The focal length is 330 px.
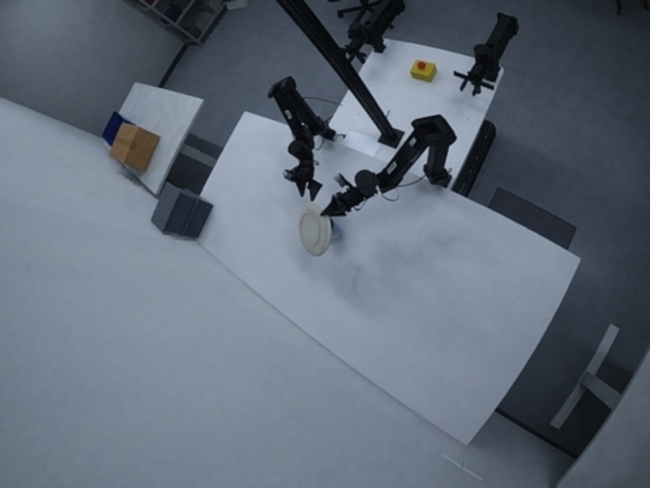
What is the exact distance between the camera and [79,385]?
1.489 feet

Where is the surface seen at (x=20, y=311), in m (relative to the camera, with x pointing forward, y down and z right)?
(0.490, 0.148, -0.669)

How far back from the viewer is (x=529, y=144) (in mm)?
1705

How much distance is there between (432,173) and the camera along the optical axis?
42.45 inches

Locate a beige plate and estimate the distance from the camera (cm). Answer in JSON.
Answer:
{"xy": [315, 236], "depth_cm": 113.4}

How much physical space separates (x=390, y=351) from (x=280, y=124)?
48.59 inches

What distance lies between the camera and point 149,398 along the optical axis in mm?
547

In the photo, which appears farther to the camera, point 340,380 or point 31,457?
point 340,380

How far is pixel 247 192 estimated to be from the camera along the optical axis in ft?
5.477

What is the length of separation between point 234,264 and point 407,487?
129.2cm

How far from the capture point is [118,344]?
0.639 metres

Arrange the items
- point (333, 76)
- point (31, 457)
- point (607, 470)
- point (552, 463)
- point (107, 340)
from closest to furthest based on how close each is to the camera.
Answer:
point (31, 457) → point (107, 340) → point (607, 470) → point (552, 463) → point (333, 76)

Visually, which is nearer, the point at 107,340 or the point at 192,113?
the point at 107,340

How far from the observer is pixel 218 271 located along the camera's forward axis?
5.012 ft

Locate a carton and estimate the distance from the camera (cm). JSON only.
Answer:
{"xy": [142, 148], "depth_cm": 215.7}

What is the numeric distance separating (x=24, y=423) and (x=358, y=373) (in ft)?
3.708

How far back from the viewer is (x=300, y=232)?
1.209 meters

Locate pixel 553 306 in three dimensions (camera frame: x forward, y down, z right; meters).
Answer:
(0.935, 0.216, 0.797)

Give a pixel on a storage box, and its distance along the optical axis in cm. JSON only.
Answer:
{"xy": [198, 216], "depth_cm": 171.9}

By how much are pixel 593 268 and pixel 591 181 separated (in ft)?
1.714
